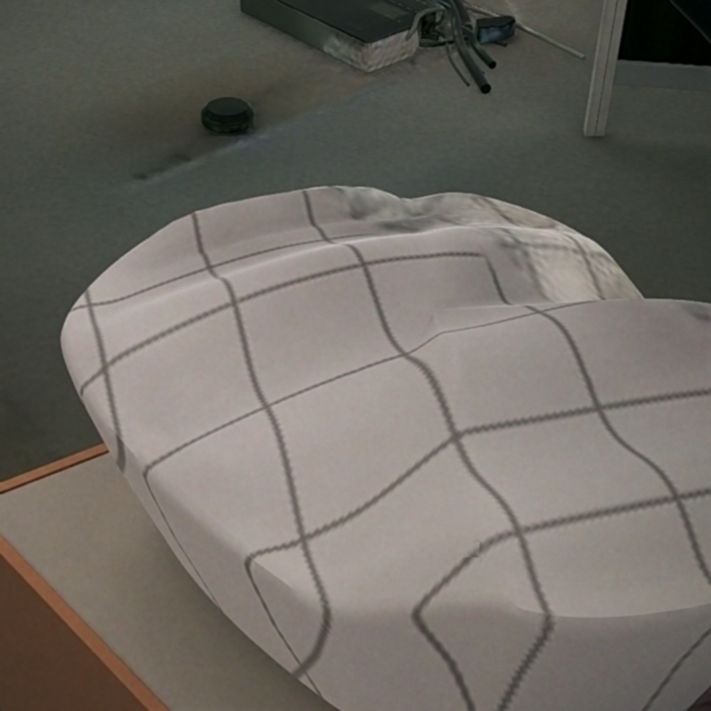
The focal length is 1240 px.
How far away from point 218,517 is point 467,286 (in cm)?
11.7

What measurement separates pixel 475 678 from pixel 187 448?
4.34 inches

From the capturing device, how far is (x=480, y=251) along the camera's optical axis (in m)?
0.426

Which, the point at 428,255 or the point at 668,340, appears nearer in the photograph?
the point at 668,340

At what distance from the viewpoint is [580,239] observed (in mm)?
463

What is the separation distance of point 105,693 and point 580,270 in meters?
0.228

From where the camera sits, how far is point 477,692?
13.53 inches

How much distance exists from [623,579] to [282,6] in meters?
1.554

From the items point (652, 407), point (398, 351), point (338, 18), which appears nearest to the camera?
point (652, 407)

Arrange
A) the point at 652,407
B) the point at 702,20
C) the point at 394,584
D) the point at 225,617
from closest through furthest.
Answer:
the point at 702,20, the point at 394,584, the point at 652,407, the point at 225,617

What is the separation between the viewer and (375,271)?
1.348ft

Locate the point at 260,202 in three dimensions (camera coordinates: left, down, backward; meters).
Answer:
(0.036, -0.058, -0.472)

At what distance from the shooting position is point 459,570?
1.024 ft

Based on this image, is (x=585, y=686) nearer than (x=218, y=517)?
Yes

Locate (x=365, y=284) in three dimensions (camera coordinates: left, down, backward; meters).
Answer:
(-0.003, -0.023, -0.408)

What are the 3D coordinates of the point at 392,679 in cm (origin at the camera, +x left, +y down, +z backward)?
(-1.1, 9.3, -35.6)

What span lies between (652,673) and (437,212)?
220mm

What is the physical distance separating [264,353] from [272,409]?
0.093 ft

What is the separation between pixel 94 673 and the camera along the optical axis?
1.452ft

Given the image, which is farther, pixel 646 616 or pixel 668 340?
pixel 668 340

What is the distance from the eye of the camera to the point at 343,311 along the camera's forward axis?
1.320 ft

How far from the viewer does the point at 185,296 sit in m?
0.416

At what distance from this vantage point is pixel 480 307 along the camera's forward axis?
0.402 meters
